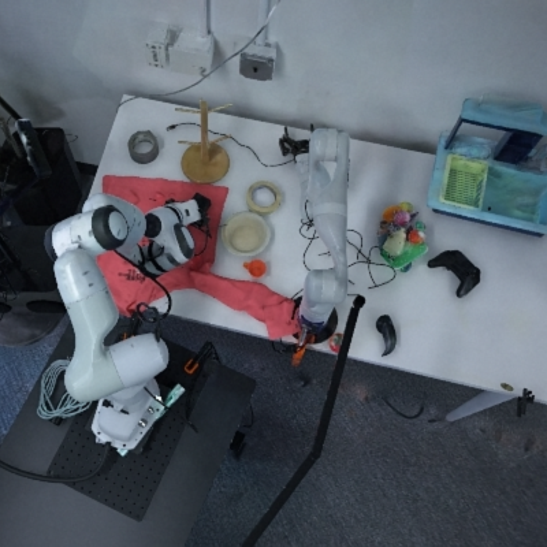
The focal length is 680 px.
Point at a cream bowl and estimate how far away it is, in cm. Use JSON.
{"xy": [249, 233], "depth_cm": 222.4}
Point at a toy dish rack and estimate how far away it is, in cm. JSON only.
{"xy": [457, 163], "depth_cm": 220.5}
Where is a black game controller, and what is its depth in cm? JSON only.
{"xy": [449, 256], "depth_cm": 211.8}
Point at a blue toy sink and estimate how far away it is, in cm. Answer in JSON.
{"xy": [534, 192], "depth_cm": 223.3}
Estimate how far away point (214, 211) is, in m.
2.247
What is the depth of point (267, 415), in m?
2.739
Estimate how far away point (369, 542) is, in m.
2.557
